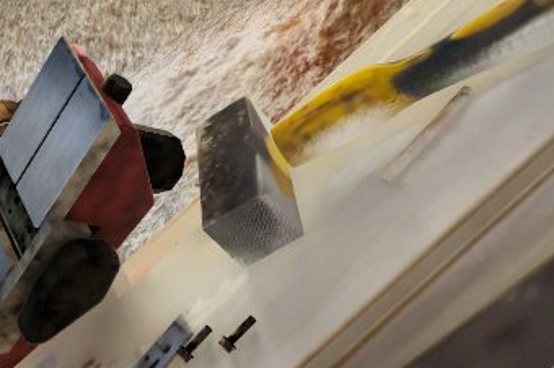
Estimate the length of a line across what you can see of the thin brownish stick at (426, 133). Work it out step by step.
Actual size ≈ 7.5 cm
Opposite edges: (383, 181), (470, 87)
Size in the image = √((470 − 383)² + (181 − 87)²) = 128 px
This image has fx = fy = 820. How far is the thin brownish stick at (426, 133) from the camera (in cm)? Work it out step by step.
Distance = focal length × actual size ÷ size in the image = 820 × 7.5 ÷ 128 = 48.0 cm
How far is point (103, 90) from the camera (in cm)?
45.8
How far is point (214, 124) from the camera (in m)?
0.54
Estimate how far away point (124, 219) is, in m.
0.50
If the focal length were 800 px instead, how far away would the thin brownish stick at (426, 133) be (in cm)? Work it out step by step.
Distance = focal length × actual size ÷ size in the image = 800 × 7.5 ÷ 128 = 46.9 cm
